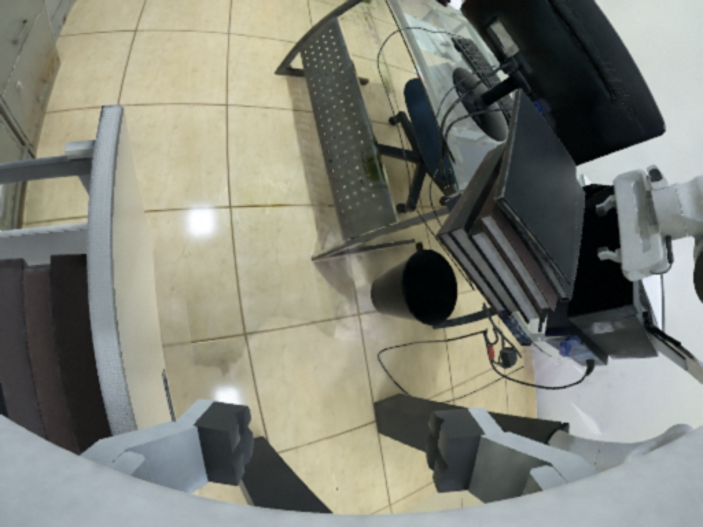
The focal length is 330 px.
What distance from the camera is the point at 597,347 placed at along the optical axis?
0.676 m

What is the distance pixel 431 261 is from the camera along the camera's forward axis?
49.82 inches

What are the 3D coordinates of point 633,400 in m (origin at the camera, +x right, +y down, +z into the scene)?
(1.505, 0.729, 1.183)

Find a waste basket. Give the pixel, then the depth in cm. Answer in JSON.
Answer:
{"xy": [392, 294], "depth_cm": 117.6}

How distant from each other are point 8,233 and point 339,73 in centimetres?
111.6

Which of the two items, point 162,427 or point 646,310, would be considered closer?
point 162,427

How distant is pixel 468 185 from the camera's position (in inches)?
23.93

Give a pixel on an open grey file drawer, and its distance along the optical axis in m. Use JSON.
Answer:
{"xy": [113, 210], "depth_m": 0.123}

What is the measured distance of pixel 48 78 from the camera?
0.728 meters

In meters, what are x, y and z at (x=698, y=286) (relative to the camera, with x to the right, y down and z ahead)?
(0.468, 0.031, 0.264)

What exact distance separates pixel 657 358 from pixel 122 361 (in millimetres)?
1952

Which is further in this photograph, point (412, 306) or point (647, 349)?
point (412, 306)

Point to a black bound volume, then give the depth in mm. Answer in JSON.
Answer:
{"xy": [532, 176], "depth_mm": 434}

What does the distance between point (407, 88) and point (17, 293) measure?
3.980 ft

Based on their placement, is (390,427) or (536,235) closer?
(536,235)

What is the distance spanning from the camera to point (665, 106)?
92.4 centimetres

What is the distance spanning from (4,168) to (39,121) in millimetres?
1253

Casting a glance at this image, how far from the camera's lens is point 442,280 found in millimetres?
1284

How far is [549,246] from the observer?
1.388 feet

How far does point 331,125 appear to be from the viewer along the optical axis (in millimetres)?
1085
